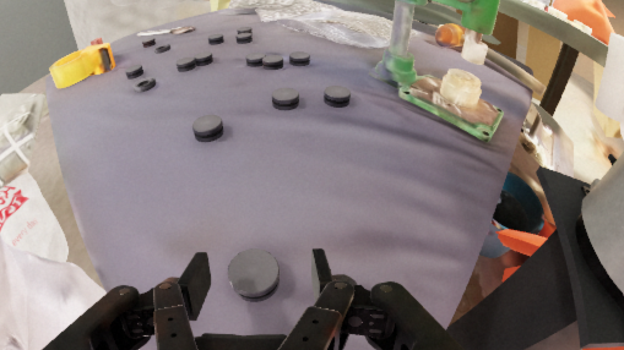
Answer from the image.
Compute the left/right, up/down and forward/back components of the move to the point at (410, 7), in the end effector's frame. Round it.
19 cm to the right; 25 cm up; 22 cm forward
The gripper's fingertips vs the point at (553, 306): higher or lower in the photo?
higher
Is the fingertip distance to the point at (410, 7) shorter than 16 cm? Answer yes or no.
no
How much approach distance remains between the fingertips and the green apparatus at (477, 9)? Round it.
13 cm
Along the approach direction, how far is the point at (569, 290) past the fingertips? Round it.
3 cm
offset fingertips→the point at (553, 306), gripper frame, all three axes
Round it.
35 cm to the right; 11 cm down; 4 cm forward
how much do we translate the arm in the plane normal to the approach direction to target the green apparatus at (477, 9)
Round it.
24 cm to the right; 23 cm up
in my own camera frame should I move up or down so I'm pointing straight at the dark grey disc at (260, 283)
down
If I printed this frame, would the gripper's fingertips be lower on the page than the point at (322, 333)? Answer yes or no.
no
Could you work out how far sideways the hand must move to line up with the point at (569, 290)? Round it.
35 cm to the right
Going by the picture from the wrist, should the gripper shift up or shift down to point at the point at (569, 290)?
down
